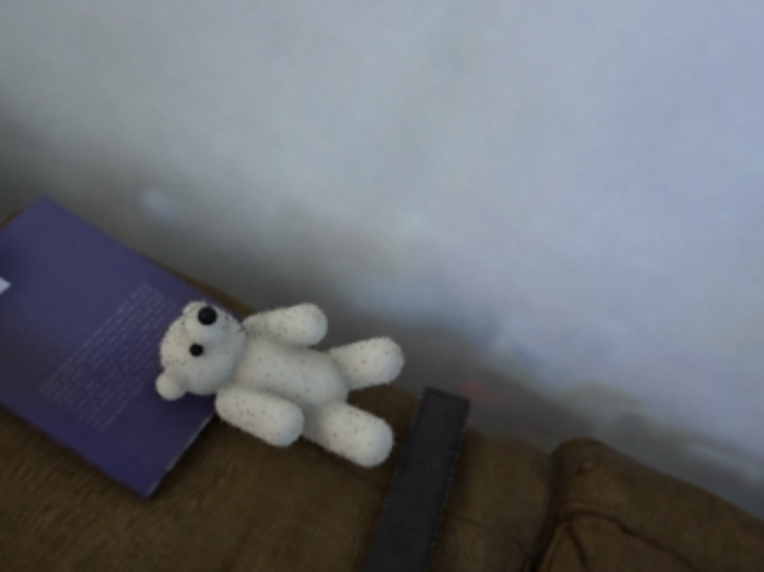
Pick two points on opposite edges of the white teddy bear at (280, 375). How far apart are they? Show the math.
True span: about 10.4 cm
Edge pixels: (265, 440), (298, 303)
Span in the image = sqrt((298 - 265)^2 + (440 - 303)^2) = 141 px
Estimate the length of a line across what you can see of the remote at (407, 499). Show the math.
True span: about 4.3 cm
Edge pixels: (387, 493), (442, 511)
Span in the image = sqrt((442 - 387)^2 + (511 - 493)^2) = 58 px
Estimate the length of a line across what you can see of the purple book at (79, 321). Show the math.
True span: about 16.1 cm
Edge pixels: (17, 417), (129, 247)
Span in the image = sqrt((129 - 17)^2 + (417 - 247)^2) = 204 px
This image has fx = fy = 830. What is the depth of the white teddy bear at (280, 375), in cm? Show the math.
Depth = focal length * true span / span in the image = 830 * 10.4 / 141 = 61.2 cm
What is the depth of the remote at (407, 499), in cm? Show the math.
Depth = focal length * true span / span in the image = 830 * 4.3 / 58 = 61.5 cm
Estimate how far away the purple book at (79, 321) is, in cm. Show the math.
Depth = focal length * true span / span in the image = 830 * 16.1 / 204 = 65.5 cm
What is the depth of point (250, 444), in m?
0.63
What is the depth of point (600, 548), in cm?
62.9
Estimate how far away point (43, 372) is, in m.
0.60
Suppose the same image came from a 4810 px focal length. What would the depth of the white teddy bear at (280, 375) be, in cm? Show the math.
Depth = focal length * true span / span in the image = 4810 * 10.4 / 141 = 354.8 cm
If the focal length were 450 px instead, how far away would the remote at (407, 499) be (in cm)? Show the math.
Depth = focal length * true span / span in the image = 450 * 4.3 / 58 = 33.4 cm
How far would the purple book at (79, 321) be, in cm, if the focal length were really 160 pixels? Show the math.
Depth = focal length * true span / span in the image = 160 * 16.1 / 204 = 12.6 cm
